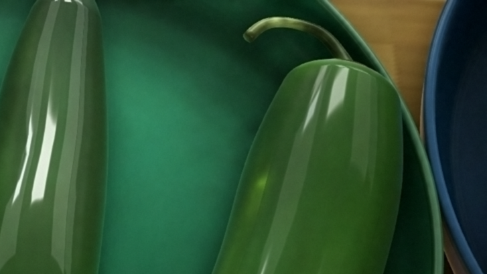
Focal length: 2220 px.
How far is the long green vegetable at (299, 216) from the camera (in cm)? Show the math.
Physical size ≈ 3.7 cm
Endpoints: (233, 202), (392, 237)
Size in the image = √((392 - 233)² + (237 - 202)²) = 163 px
Depth = focal length × physical size / size in the image = 2220 × 3.7 / 163 = 50.4 cm
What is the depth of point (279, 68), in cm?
55.0
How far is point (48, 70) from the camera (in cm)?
50.9
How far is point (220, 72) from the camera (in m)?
0.547
